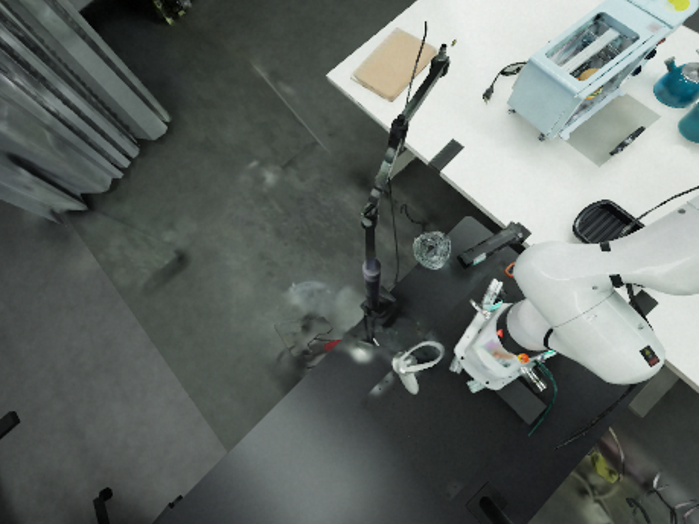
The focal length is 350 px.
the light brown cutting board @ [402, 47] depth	126 cm
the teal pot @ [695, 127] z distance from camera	104 cm
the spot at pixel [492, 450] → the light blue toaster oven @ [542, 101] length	94 cm
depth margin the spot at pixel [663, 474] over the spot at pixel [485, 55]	26 cm
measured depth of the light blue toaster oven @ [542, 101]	103 cm
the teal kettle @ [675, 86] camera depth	108 cm
